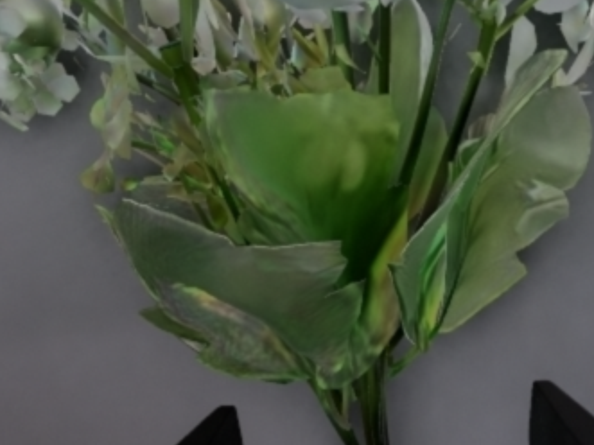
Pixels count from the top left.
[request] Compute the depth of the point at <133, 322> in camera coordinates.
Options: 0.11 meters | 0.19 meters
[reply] 0.19 meters
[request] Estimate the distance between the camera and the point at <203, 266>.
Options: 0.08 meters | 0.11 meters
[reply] 0.11 meters
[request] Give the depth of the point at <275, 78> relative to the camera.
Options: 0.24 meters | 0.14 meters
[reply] 0.14 meters
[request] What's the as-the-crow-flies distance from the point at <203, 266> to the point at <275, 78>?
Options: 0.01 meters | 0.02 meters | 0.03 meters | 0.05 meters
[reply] 0.05 meters
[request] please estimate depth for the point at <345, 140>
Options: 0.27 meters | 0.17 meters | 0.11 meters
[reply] 0.11 meters
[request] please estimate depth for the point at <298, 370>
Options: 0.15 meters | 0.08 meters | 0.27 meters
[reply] 0.15 meters
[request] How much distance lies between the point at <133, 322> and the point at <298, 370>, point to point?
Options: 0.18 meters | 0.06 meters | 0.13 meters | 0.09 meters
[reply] 0.06 meters
